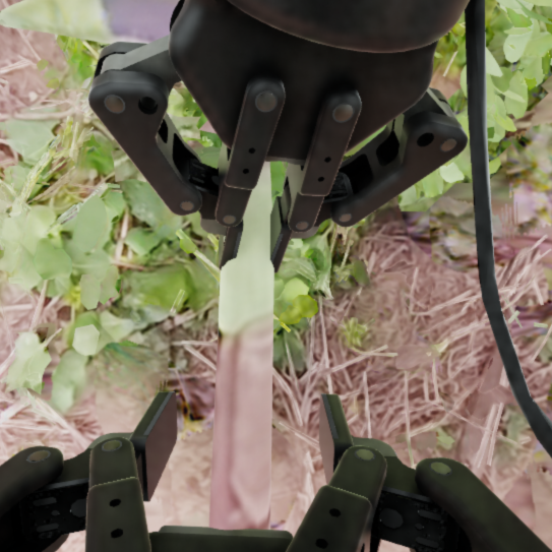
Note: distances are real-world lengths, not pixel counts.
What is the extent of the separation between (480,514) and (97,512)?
0.273 ft

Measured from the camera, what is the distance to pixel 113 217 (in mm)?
509

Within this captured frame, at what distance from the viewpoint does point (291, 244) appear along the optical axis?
1.585 feet

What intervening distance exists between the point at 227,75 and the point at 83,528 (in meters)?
0.137

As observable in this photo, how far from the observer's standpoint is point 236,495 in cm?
17.8

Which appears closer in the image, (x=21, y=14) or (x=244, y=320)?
(x=244, y=320)

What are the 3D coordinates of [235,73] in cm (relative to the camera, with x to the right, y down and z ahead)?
(-1.3, -6.1, 12.1)

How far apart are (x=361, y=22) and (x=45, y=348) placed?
517 millimetres

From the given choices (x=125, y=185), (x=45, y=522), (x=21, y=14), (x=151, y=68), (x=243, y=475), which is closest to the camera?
(x=45, y=522)

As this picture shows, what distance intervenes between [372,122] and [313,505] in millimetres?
120

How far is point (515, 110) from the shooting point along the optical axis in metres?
0.532

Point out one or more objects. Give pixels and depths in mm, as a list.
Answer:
- fallen green leaf (31, 370): 469 mm

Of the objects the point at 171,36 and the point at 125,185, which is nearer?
the point at 171,36

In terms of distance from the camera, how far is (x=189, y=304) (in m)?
0.518

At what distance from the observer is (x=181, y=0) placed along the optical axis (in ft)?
0.386

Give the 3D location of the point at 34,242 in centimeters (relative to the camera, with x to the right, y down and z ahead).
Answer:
(-31.7, -4.3, 50.0)

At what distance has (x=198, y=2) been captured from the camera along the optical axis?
105mm

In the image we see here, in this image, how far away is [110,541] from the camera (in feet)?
0.237
